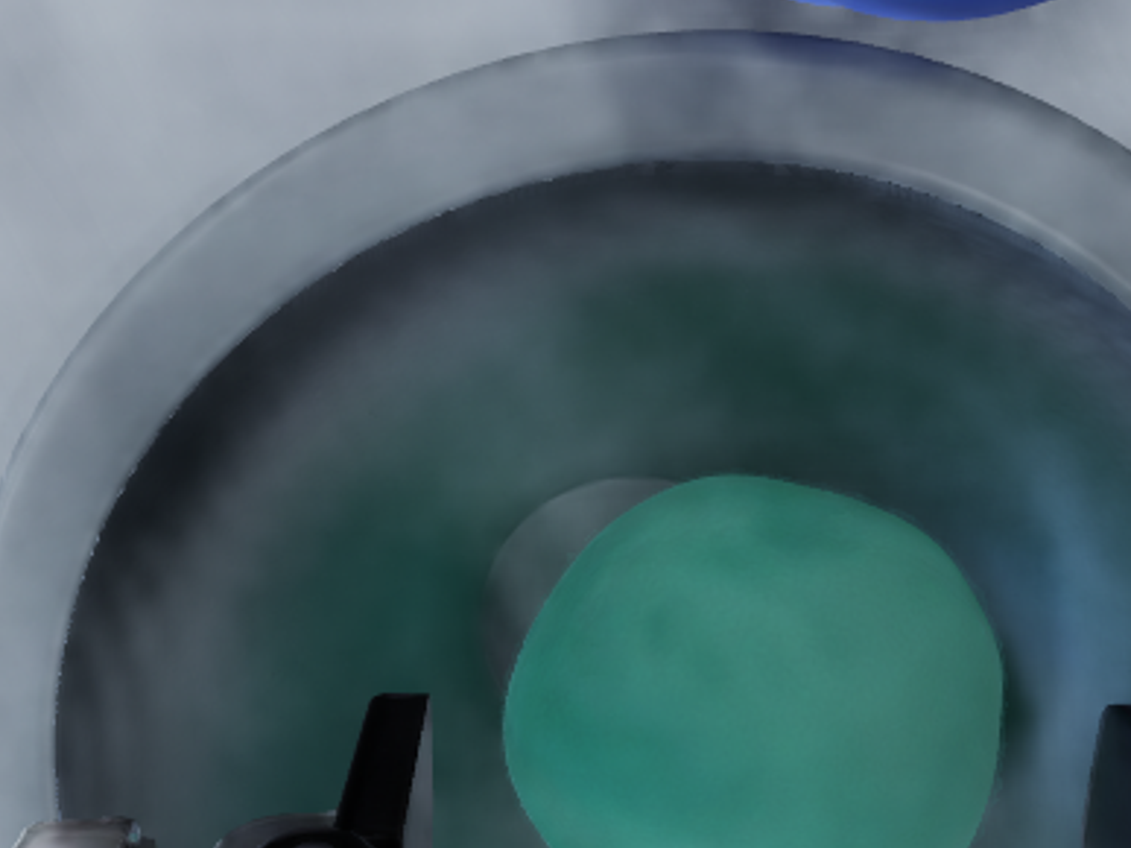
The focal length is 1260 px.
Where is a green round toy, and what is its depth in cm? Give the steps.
Position in the image: (647, 697)
Edge pixels: (511, 663), (1005, 755)
Size in the image = sqrt((1005 - 511)**2 + (755 - 663)**2) = 502 px
True size ~ 6.4 cm
Distance = focal length * true size / size in the image = 1260 * 6.4 / 502 = 16.1 cm
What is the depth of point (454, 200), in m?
0.122
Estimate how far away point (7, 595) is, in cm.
13.6
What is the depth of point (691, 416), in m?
0.189
